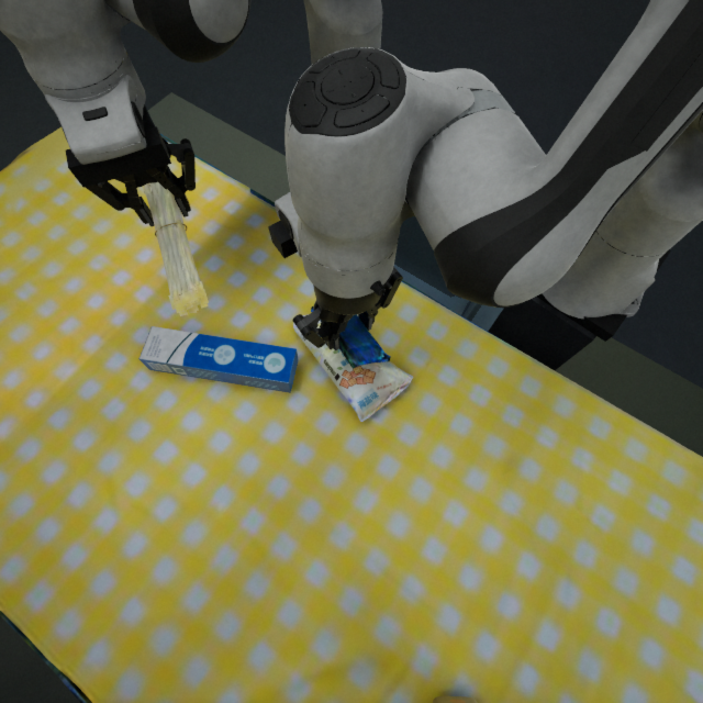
depth to the point at 255,566 = 21.1 in.
depth to the point at 151,668 = 19.4 in.
the point at 693,170 distance from lens = 17.9 in.
depth at the point at 328,112 = 9.6 in.
